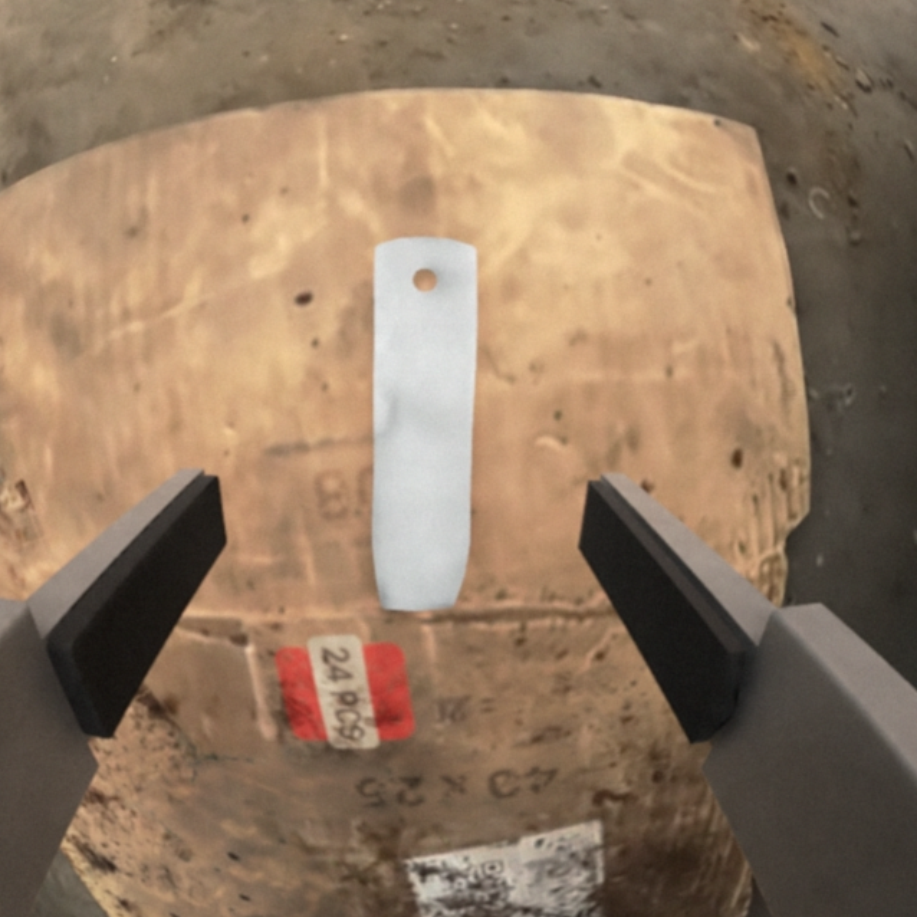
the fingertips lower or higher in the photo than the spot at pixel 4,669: Higher.
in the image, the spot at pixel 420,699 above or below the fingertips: Below.
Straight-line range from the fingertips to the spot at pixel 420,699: 11.6 cm.
